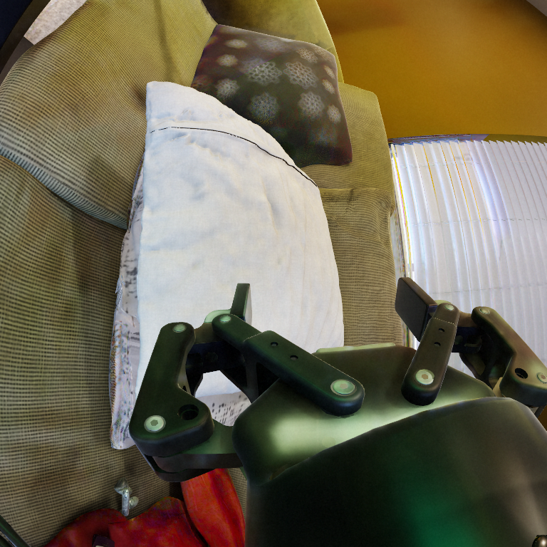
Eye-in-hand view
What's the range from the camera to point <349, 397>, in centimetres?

6.6

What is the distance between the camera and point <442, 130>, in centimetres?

105.5

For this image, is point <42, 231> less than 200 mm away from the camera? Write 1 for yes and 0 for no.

0

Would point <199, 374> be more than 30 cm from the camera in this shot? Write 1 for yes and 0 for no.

0

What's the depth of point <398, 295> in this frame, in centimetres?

15.5

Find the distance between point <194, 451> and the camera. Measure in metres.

0.064

